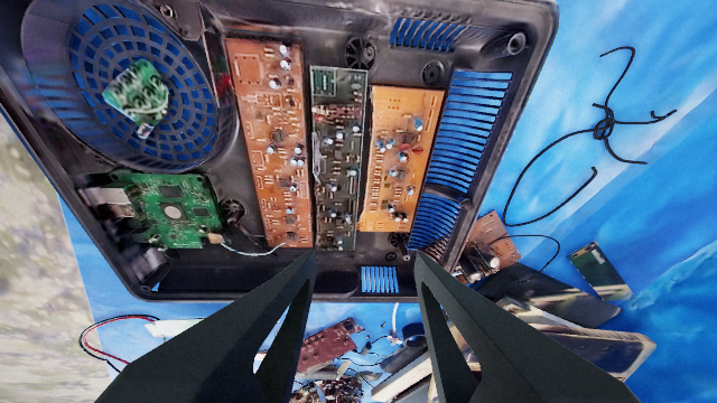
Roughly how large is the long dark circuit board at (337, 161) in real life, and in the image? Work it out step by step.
Physical span ≈ 19.1 cm
Edge pixels: (337, 67), (337, 250)
Span in the image = 250 − 67 = 183 px
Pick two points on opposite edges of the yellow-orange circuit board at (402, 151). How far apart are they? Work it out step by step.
Physical span ≈ 15.2 cm
Edge pixels: (397, 231), (407, 87)
Span in the image = √((407 − 397)² + (231 − 87)²) = 144 px
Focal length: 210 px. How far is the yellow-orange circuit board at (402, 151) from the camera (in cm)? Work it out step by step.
Depth = focal length × physical span / span in the image = 210 × 15.2 / 144 = 22.2 cm
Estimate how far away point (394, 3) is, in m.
0.126
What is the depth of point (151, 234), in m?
0.225
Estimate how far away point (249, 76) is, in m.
0.166
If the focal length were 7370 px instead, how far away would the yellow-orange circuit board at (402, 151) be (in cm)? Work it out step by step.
Depth = focal length × physical span / span in the image = 7370 × 15.2 / 144 = 777.9 cm
